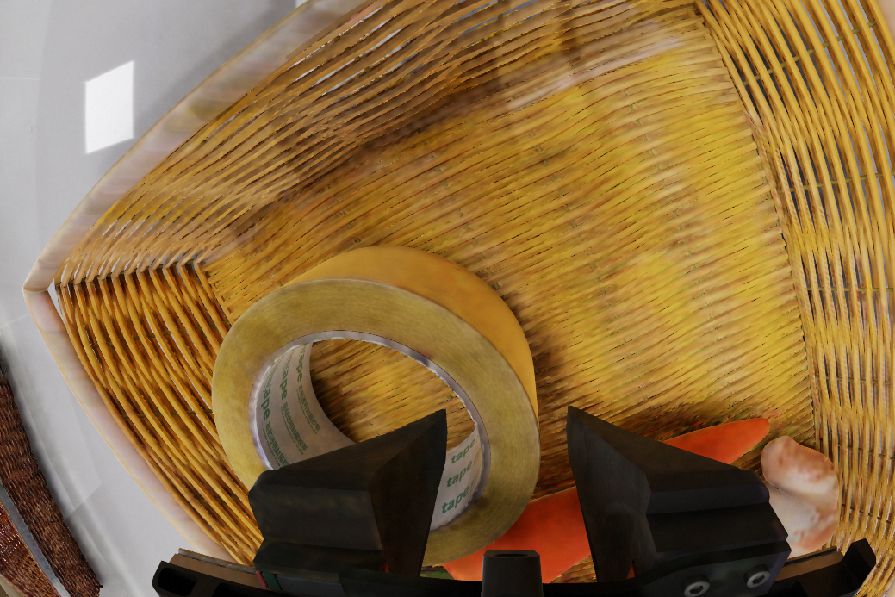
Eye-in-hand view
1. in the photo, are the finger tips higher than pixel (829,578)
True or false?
true
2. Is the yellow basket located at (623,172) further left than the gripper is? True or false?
false
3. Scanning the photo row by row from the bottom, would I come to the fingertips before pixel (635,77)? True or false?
true
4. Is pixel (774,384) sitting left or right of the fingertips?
right
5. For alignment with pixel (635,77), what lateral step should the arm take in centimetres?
right: 4.5
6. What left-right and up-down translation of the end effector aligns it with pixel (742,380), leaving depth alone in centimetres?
right: 10.3 / up: 0.3
